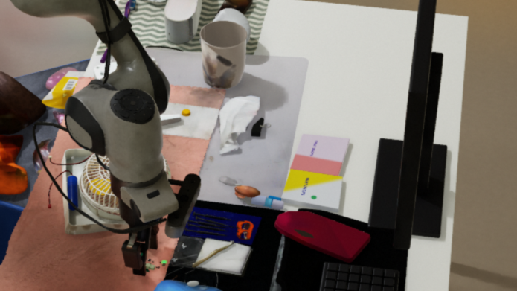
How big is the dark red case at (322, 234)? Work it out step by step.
Actual size ≈ 16.5 cm
Opposite edges: (277, 217), (362, 249)
Size in the image = √((362 - 277)² + (249 - 217)²) = 91 px
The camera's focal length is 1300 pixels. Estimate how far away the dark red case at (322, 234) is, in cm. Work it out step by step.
Depth = focal length × actual size / size in the image = 1300 × 16.5 / 91 = 235.7 cm
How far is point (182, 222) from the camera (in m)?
2.072
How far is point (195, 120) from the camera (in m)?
2.516
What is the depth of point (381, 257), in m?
2.257
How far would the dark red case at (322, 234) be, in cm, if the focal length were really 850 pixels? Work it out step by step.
Depth = focal length × actual size / size in the image = 850 × 16.5 / 91 = 154.1 cm
